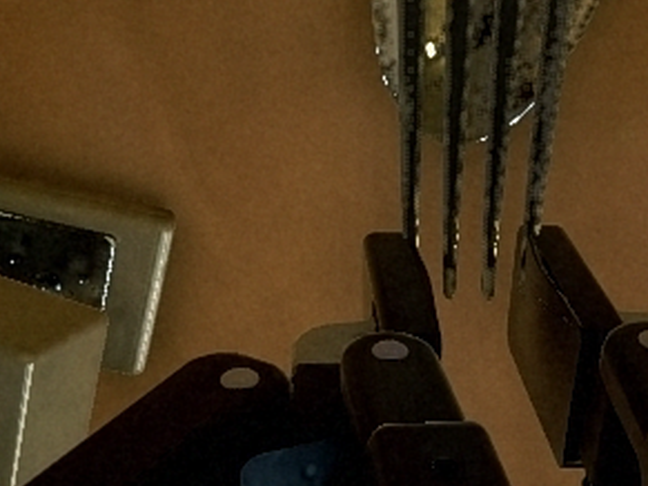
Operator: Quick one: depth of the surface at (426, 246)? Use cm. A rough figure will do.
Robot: About 22 cm.
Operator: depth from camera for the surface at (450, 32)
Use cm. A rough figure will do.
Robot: About 16 cm.
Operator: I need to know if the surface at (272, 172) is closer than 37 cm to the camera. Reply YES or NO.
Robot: YES.
